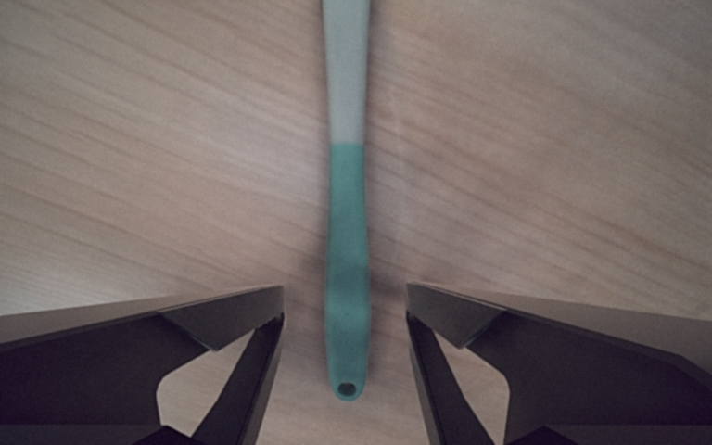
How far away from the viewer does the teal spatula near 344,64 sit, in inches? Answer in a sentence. The teal spatula near 344,64 appears at a camera distance of 3 in.
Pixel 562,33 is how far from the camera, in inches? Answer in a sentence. The estimated depth of pixel 562,33 from the camera is 3 in.
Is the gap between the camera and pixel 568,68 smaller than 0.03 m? No
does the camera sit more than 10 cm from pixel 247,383 No
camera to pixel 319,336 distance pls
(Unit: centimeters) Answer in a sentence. Seen from the camera, pixel 319,336 lies at a depth of 11 cm.
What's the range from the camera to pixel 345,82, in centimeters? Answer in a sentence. Along the camera's viewing axis, pixel 345,82 is 7 cm out.
